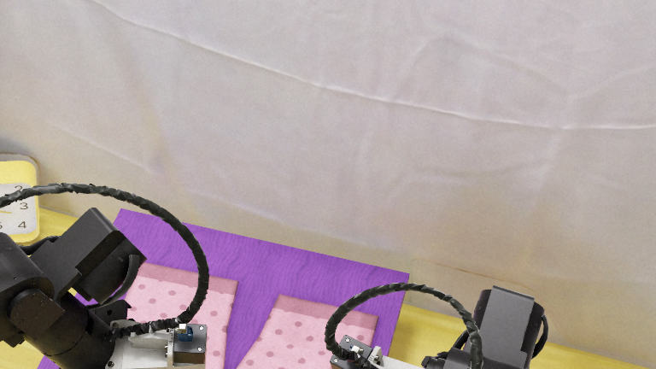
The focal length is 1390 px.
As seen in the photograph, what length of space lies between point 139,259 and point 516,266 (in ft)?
1.812

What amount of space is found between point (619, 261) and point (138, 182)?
0.583 m

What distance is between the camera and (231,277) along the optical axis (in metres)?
1.616

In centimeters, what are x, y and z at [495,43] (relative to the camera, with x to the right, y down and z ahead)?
(16.5, -13.9, 136.0)

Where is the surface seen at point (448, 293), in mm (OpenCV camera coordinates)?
(148, 134, 1707)

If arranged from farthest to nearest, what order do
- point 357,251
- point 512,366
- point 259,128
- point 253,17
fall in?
point 357,251 → point 259,128 → point 253,17 → point 512,366

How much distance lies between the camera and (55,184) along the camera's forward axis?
1.102m

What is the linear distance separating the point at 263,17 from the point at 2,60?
359 millimetres

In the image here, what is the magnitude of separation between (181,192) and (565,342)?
19.99 inches

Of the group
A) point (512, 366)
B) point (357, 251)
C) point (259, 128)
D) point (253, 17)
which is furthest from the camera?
point (357, 251)

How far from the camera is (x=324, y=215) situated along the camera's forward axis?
1648 millimetres

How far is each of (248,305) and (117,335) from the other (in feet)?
1.119

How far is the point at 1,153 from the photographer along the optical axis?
1.762 meters

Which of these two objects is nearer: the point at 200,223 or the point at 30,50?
the point at 30,50

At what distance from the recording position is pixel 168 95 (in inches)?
61.53

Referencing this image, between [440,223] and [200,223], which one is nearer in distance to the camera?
[440,223]

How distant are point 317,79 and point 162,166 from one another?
0.852 feet

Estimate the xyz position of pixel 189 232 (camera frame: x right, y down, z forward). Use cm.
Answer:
(-11.7, 4.1, 117.2)

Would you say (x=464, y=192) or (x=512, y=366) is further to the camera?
(x=464, y=192)

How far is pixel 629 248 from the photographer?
1537mm

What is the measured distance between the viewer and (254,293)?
1599mm

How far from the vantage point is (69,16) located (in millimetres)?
1525

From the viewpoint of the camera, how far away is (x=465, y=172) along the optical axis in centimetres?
150.5
